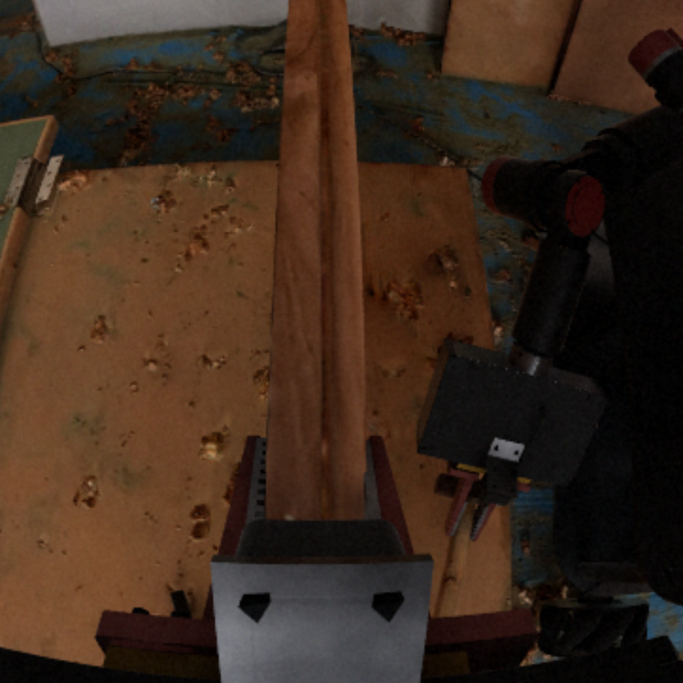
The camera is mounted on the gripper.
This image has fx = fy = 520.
From the end effector fingertips to the spot at x=546, y=291 it is 11 inches.
From the end effector fingertips to the spot at x=516, y=168 it is 13 inches.
From the end effector fingertips to the spot at x=583, y=200 it is 12 inches.
To line the gripper up with the wooden trim strip located at x=300, y=259, it should move 0 inches left and 2 inches up.
In camera coordinates, the wooden trim strip located at x=300, y=259 has a depth of 6 inches.
